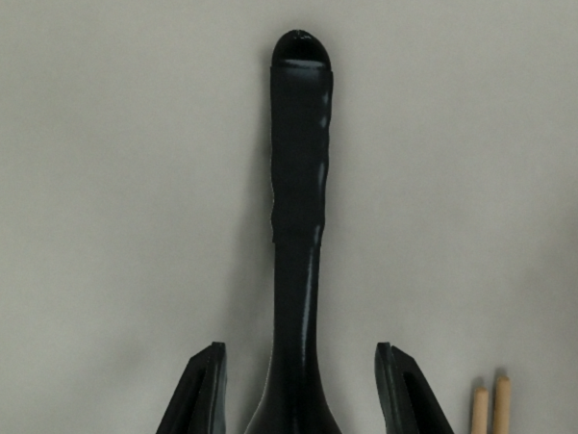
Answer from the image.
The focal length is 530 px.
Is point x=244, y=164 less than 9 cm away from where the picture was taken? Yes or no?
no

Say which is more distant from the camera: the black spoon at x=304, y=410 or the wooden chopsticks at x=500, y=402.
the wooden chopsticks

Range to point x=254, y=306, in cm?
16.2 cm

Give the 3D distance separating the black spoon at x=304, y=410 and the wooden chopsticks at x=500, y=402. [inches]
2.6 in

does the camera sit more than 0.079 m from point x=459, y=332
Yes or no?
yes

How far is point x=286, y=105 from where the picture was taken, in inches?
5.9 in

